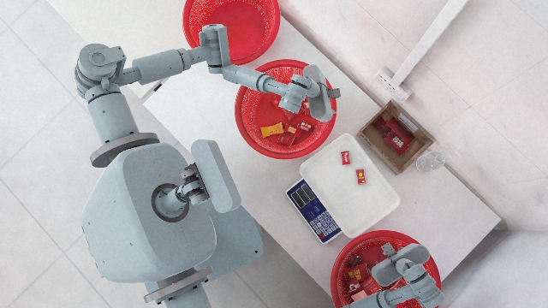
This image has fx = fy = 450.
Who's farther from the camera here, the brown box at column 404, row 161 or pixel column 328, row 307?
pixel column 328, row 307

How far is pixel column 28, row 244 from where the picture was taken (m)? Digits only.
2.41

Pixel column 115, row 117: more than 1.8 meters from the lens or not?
No

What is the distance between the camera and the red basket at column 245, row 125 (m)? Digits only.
1.55

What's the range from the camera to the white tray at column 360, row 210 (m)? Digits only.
1.48

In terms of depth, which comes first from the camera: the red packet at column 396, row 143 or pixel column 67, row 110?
red packet at column 396, row 143

